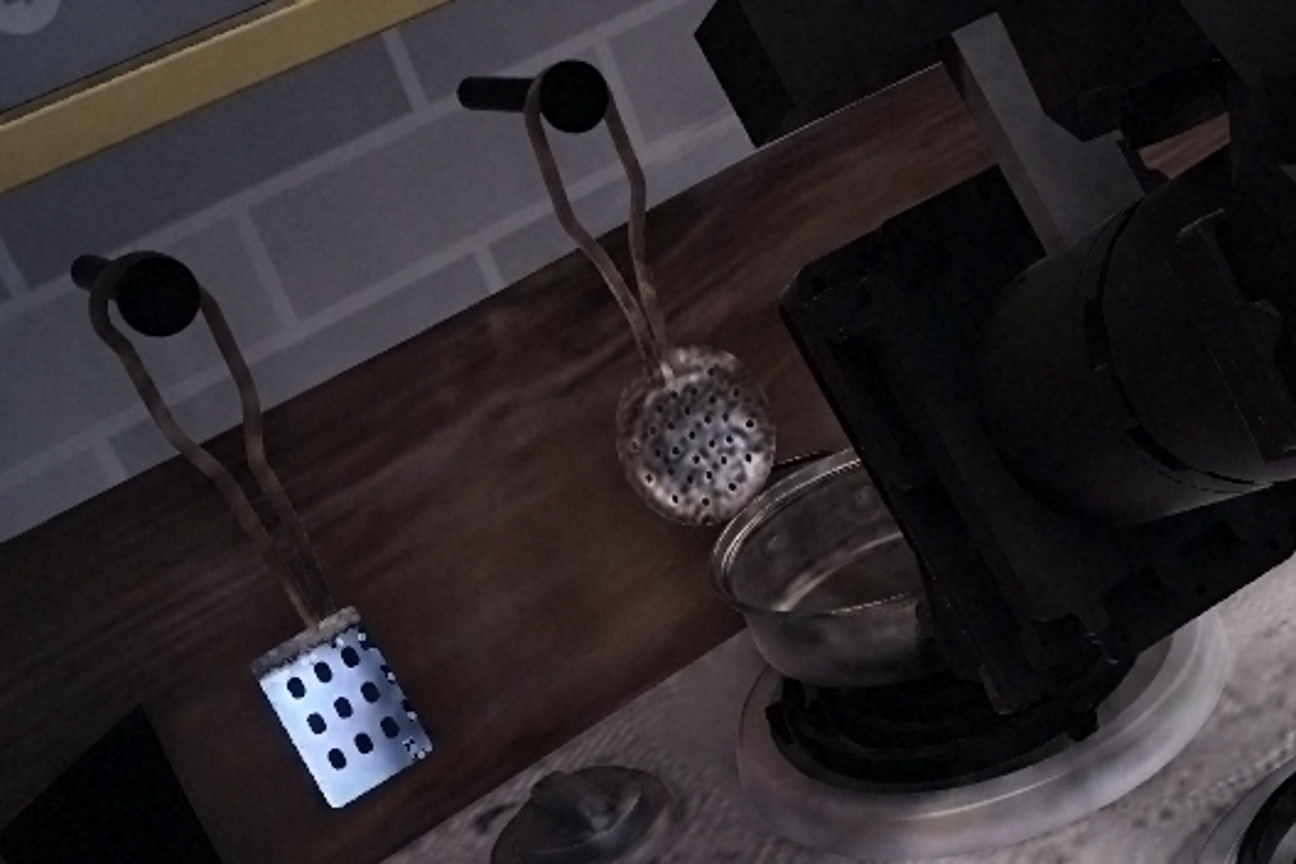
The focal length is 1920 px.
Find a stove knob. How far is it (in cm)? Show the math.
Position in the image: (560, 801)
Edge pixels: (510, 836), (647, 791)
Size in pixels = √((647 - 510)² + (836 - 791)²) = 144 px
Physical size ≈ 3.9 cm
Depth = focal length × physical size / size in pixels = 1920 × 3.9 / 144 = 52.0 cm
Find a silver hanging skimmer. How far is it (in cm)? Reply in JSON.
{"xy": [666, 369], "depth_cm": 50.9}
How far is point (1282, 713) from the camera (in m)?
0.47
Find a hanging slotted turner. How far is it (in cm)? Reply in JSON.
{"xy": [354, 779], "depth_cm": 47.9}
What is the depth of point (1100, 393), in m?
0.33
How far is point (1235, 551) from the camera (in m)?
0.40
